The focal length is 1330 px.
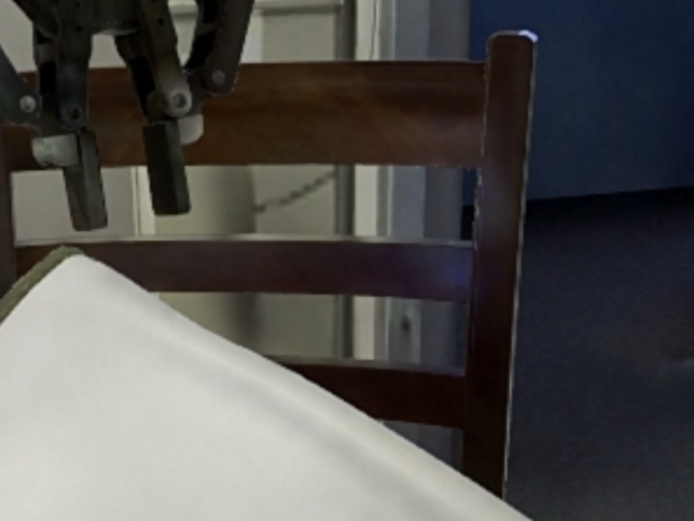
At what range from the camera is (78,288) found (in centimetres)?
56.6

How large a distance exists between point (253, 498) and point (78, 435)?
0.328ft

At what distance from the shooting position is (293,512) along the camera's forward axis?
43.1 cm

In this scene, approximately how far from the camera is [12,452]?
0.525m

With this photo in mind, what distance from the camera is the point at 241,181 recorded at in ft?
6.618

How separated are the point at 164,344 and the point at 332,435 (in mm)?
101

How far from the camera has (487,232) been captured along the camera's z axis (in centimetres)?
97.4

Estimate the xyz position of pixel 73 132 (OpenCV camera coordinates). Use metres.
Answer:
(-0.104, -0.049, 0.500)

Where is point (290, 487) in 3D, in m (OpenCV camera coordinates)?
(-0.019, 0.076, 0.440)

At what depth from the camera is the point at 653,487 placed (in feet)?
7.512

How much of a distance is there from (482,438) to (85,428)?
0.527 m

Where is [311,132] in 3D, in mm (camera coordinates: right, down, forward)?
(-27, -96, 1003)

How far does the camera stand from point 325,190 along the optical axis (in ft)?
6.745

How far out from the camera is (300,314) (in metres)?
2.116

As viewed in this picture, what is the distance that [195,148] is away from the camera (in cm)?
101.1
